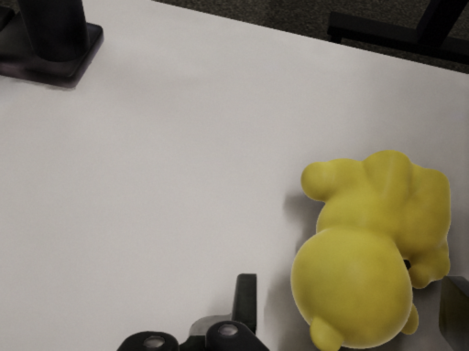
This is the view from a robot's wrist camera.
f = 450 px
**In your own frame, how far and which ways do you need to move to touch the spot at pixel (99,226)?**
left 10.0 cm, then up 1.5 cm, then forward 2.7 cm

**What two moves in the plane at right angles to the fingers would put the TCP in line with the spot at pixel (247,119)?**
left 3.7 cm, then up 5.7 cm

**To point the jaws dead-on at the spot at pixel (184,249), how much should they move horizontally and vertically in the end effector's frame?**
left 6.3 cm, then up 0.6 cm

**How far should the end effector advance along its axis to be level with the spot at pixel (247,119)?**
about 8.4 cm

